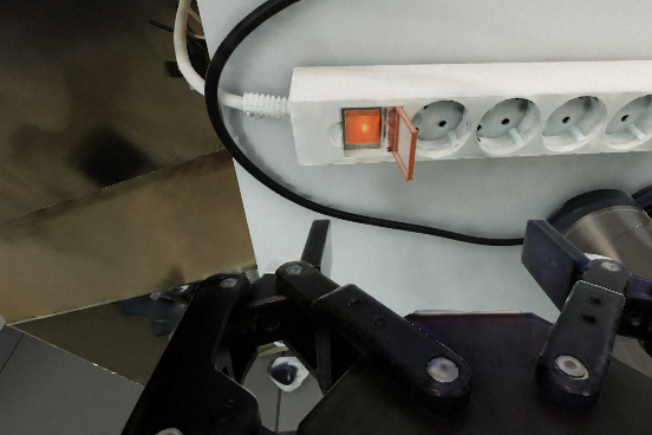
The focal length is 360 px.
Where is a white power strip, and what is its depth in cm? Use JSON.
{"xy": [337, 99], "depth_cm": 19.3}
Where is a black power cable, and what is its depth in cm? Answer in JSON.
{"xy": [268, 11], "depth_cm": 18.1}
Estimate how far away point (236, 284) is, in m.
0.104
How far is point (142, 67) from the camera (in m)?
0.929
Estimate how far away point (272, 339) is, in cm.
11.0
